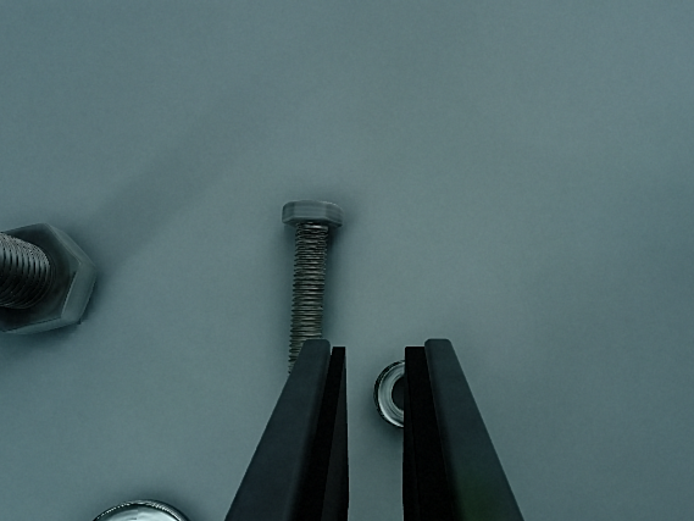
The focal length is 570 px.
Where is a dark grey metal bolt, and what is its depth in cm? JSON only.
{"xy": [306, 215], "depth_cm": 16.4}
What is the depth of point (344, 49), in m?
0.190
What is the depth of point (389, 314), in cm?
17.7
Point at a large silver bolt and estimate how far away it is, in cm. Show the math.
Location: (61, 275)
Edges: (44, 223), (44, 330)
Size in pixels = 330 - 223 = 107 px
Real size ≈ 3.2 cm
Distance = focal length × real size / size in pixels = 570 × 3.2 / 107 = 17.0 cm
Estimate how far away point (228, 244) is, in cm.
18.0
